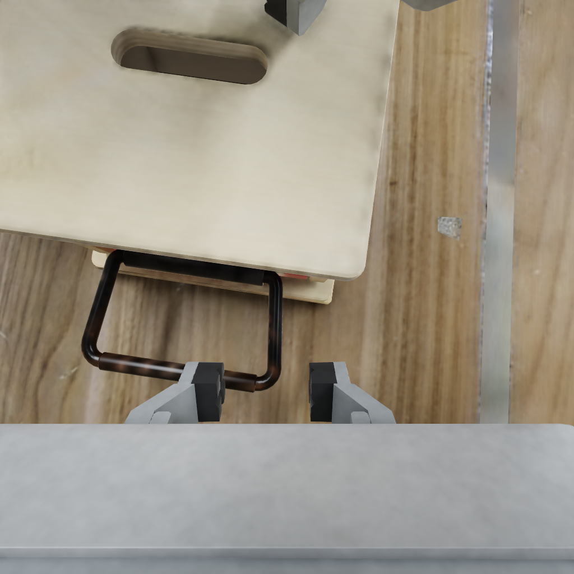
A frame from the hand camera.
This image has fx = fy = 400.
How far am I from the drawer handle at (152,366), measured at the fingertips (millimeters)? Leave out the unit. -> 63
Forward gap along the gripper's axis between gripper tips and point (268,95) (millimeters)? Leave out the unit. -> 22
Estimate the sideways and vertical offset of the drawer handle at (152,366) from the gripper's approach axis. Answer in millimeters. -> 57 left and 12 down
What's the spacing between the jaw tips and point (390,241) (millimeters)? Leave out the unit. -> 144
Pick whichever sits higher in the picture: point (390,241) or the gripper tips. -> Point (390,241).
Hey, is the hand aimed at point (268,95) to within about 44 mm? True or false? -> False.
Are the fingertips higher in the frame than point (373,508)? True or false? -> True.
